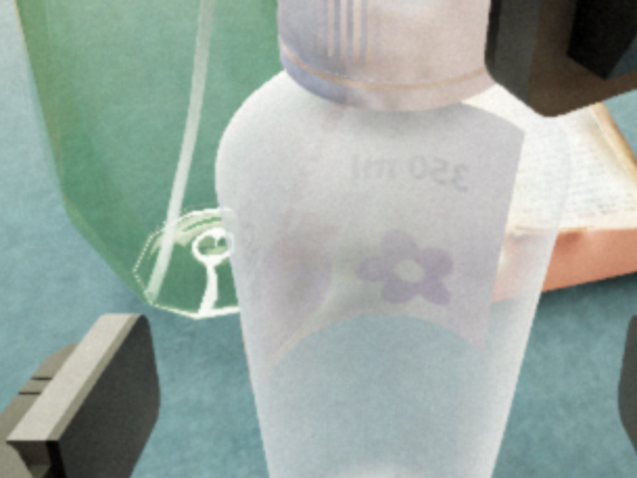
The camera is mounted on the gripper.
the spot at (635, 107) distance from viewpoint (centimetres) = 36.4
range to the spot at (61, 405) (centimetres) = 10.1
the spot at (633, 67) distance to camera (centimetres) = 6.0
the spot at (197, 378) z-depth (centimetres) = 25.6
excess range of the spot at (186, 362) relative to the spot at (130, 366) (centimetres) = 14.2
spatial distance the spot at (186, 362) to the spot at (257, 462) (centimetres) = 5.1
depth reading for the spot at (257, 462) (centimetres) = 22.9
